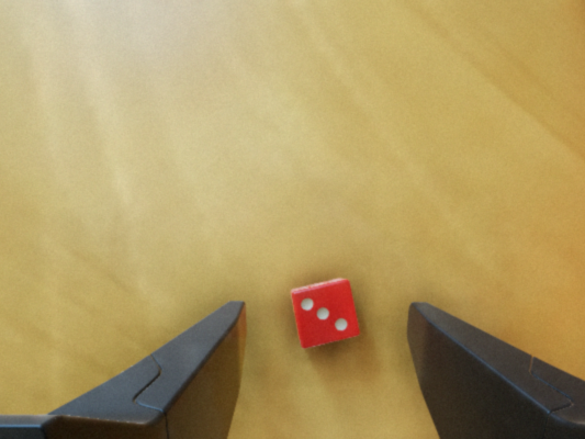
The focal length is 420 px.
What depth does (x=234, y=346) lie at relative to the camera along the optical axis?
90 millimetres

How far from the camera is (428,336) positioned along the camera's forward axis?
0.09 m

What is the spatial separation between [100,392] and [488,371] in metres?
0.06

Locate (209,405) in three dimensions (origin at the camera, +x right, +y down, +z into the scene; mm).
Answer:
(-15, 33, 74)

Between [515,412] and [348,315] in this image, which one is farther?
[348,315]

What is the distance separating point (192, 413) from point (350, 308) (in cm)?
5.1

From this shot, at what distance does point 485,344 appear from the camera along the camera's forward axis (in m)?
0.08

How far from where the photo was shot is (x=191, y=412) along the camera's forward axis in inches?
2.58

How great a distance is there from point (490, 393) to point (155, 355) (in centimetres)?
5.7

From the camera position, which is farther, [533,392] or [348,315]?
[348,315]

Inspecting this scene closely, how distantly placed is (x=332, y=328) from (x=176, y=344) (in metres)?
0.04

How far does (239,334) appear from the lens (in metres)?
0.10

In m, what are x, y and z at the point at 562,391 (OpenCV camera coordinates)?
(0.040, 0.025, 0.061)

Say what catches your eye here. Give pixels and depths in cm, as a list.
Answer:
- red die (313, 304): 10.6 cm

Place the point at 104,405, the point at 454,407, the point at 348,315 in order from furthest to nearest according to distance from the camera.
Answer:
the point at 348,315 > the point at 454,407 > the point at 104,405

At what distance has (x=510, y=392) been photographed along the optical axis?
6.3 centimetres

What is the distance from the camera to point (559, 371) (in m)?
0.07

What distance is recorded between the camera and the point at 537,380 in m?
0.06
